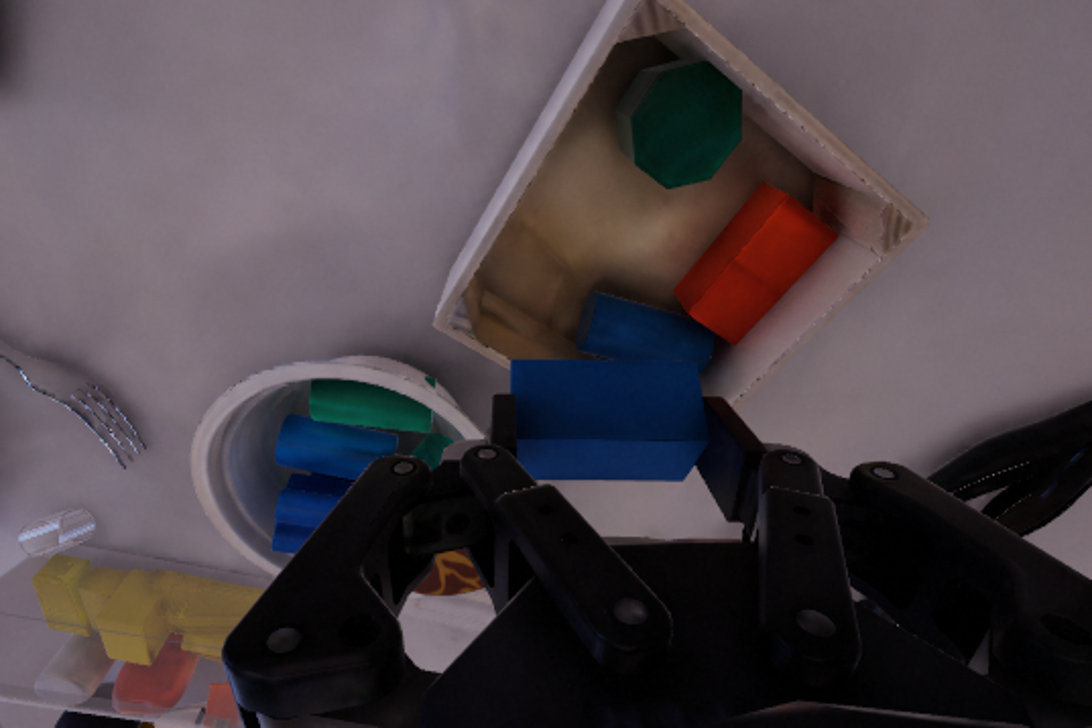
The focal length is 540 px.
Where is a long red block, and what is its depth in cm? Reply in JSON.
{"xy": [761, 236], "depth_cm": 22.4}
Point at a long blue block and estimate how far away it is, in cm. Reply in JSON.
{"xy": [570, 432], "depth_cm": 15.9}
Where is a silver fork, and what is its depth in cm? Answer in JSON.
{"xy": [68, 383], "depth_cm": 29.1}
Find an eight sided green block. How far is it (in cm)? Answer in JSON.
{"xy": [684, 131], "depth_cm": 19.4}
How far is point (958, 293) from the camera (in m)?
0.27
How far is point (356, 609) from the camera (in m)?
0.08
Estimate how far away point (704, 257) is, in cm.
25.4
